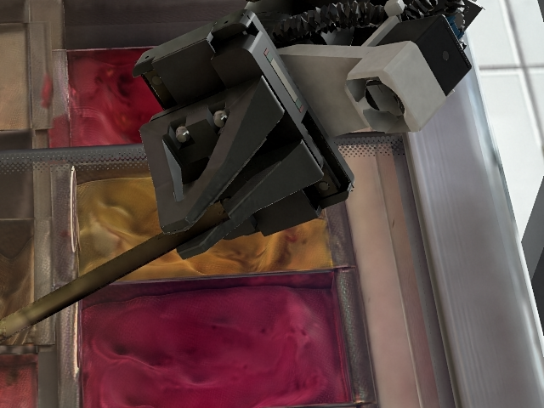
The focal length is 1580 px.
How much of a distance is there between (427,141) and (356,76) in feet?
1.544

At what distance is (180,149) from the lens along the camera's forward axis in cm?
71.2

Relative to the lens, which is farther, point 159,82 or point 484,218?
point 484,218

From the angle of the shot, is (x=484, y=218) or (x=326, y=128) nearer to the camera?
(x=326, y=128)

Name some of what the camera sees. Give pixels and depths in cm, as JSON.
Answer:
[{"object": "spatula", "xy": [12, 324], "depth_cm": 68.5}]

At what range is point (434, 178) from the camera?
111.1 cm

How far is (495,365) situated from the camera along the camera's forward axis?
1027mm

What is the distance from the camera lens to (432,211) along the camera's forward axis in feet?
3.585

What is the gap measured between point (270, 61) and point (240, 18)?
0.024 metres

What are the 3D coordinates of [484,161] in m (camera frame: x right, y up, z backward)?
(0.152, 0.031, -1.126)

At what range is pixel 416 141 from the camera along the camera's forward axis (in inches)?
44.39

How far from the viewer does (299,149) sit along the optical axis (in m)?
0.704

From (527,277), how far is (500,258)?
2.3cm

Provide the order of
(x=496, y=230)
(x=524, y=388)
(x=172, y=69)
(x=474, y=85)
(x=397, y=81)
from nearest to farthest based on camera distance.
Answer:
(x=397, y=81) < (x=172, y=69) < (x=524, y=388) < (x=496, y=230) < (x=474, y=85)

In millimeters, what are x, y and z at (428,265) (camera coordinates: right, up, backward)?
(107, -42, -1076)

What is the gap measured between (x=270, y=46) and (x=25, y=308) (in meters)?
0.160

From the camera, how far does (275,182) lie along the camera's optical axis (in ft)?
2.274

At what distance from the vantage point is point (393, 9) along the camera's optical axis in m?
0.699
